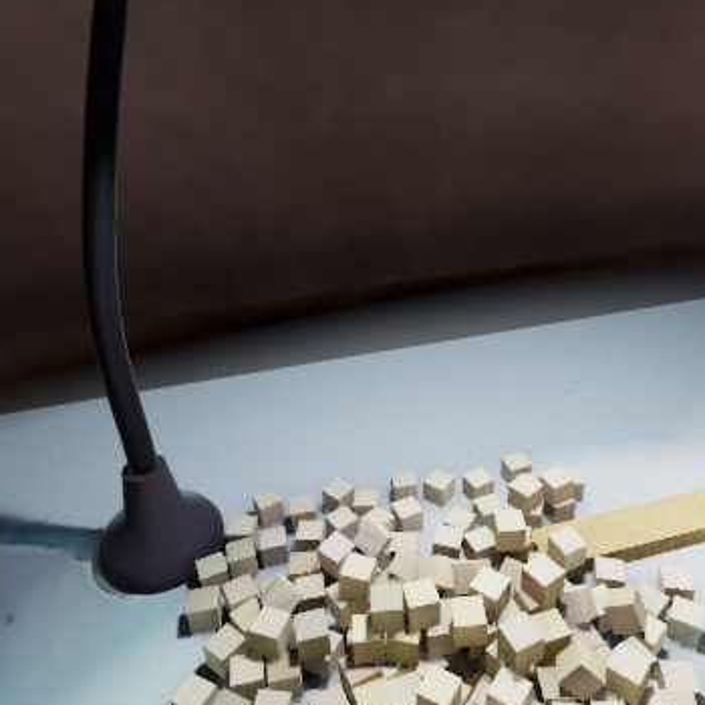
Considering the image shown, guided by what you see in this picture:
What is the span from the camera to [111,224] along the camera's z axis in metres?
0.224

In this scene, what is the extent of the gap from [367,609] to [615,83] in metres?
0.608

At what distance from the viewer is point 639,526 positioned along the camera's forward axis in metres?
0.253

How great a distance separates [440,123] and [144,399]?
0.407 meters

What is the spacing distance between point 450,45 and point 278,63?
6.34 inches

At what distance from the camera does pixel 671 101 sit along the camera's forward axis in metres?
0.659

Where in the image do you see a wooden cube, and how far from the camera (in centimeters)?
(502,695), 18.8 centimeters

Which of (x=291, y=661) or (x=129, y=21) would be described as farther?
(x=129, y=21)

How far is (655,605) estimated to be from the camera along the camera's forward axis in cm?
21.9

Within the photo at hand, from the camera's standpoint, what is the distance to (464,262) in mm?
703

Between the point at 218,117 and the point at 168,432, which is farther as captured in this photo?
the point at 218,117

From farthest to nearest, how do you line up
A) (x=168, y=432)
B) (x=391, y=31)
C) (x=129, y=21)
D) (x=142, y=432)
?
(x=391, y=31) → (x=129, y=21) → (x=168, y=432) → (x=142, y=432)

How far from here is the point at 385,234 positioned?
0.669 m

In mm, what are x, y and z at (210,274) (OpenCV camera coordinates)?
(-138, -79, 655)

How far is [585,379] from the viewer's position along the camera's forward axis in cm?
35.7

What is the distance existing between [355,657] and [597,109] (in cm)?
61.3

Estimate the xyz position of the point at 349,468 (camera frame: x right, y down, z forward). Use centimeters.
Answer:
(0.0, 5.2, 30.9)

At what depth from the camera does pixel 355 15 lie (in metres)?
0.563
